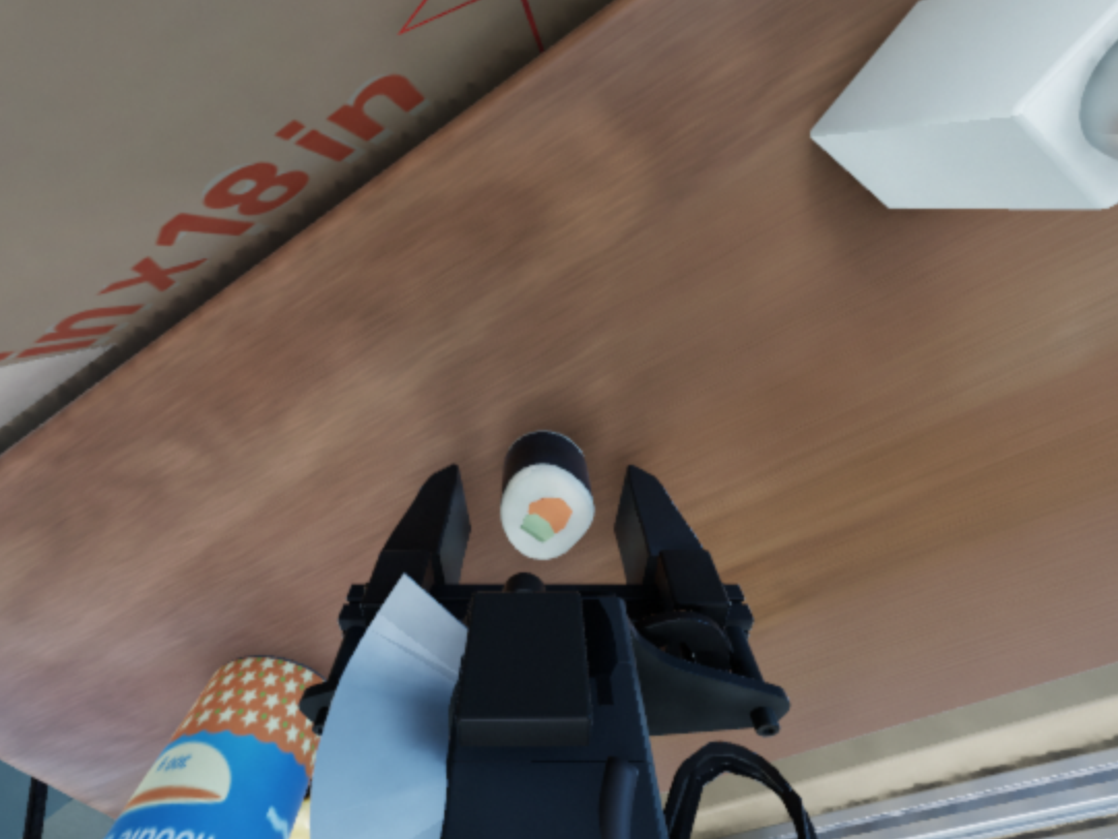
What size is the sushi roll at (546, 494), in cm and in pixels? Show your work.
True size ≈ 4.1 cm
Edges: (546, 432), (546, 560)
Size in the image = 560 − 432 = 128 px
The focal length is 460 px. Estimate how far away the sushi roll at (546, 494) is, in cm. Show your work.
Distance = focal length × true size ÷ size in the image = 460 × 4.1 ÷ 128 = 14.7 cm
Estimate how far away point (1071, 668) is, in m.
0.217
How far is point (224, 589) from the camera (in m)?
0.200
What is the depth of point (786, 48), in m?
0.118
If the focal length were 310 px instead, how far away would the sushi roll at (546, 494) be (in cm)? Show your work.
Distance = focal length × true size ÷ size in the image = 310 × 4.1 ÷ 128 = 9.9 cm
